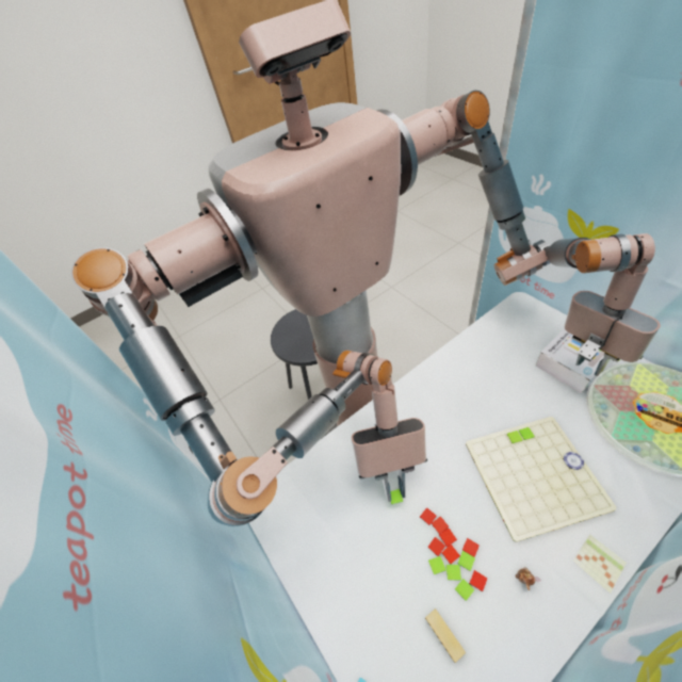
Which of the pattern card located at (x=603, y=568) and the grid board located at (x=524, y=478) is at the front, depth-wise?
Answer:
pattern card
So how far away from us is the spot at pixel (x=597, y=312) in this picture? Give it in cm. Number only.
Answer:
71.4
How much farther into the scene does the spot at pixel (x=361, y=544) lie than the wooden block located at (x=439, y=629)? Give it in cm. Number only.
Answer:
11.8
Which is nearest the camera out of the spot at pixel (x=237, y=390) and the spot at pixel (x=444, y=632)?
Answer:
spot at pixel (x=444, y=632)
